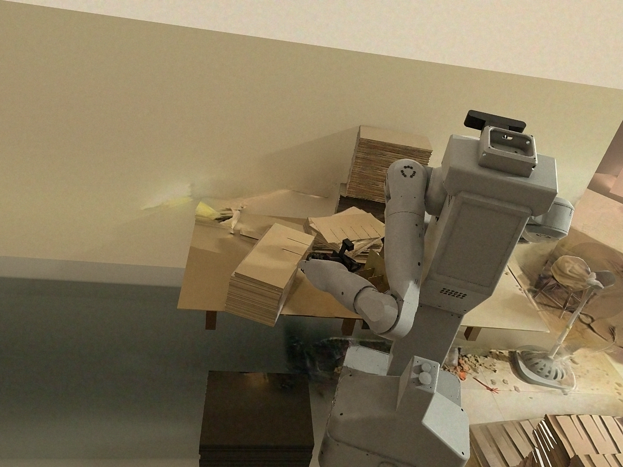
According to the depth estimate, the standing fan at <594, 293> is 2.15 m from the camera.
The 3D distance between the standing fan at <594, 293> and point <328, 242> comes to 1.24 m.
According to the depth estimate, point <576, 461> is 1.43 m from the camera.
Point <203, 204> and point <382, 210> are 0.92 m apart.
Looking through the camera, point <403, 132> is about 2.35 m away.
